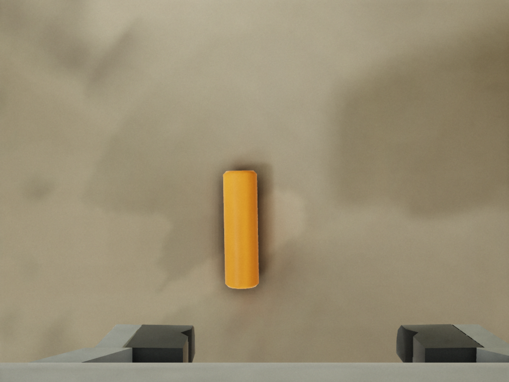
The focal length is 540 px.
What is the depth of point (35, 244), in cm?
21.1
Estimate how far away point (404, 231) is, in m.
0.21
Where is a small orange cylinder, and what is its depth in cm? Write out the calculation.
Position in the image: (243, 183)
Edges: (239, 170), (242, 288)
Span in pixels = √((242 − 239)² + (288 − 170)²) = 118 px
Real span ≈ 4.3 cm
Distance = focal length × real span / span in pixels = 540 × 4.3 / 118 = 19.7 cm
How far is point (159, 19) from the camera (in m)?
0.21
